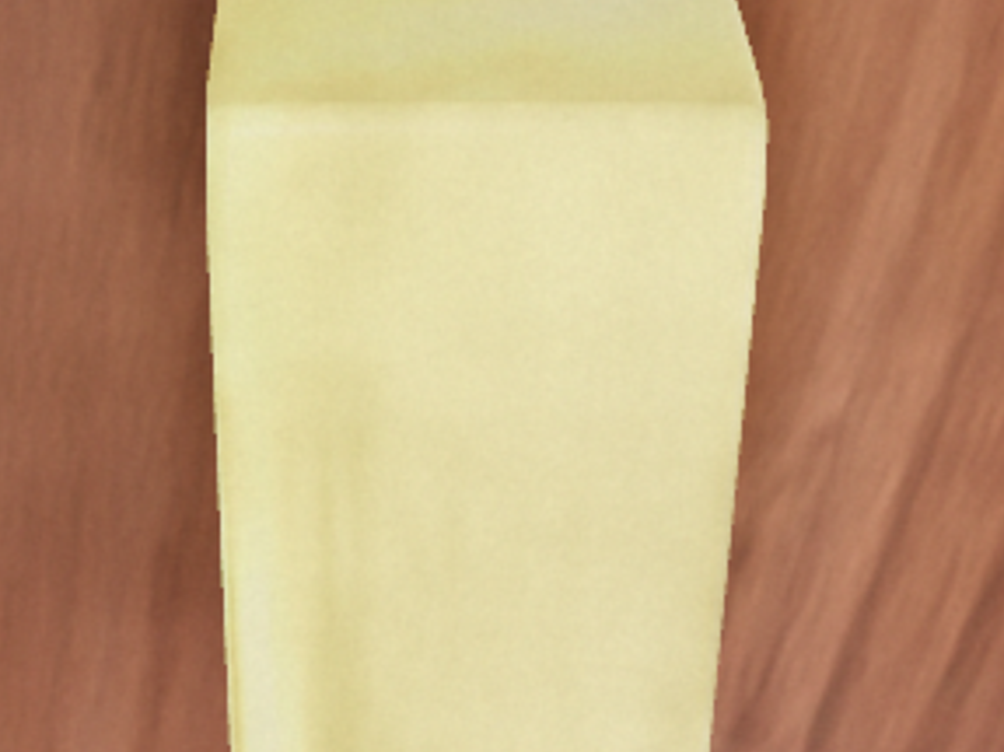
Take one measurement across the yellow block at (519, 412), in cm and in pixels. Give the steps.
Actual size ≈ 2.9 cm
Edges: (217, 412), (741, 412)
Size in pixels = 741 - 217 = 524 px
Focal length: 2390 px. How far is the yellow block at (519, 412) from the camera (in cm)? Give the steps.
Depth = focal length * actual size / size in pixels = 2390 * 2.9 / 524 = 13.2 cm
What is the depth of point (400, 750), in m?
0.14
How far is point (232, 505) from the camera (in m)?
0.14
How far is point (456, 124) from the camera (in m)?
0.12
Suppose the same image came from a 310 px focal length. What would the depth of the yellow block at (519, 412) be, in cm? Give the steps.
Depth = focal length * actual size / size in pixels = 310 * 2.9 / 524 = 1.7 cm
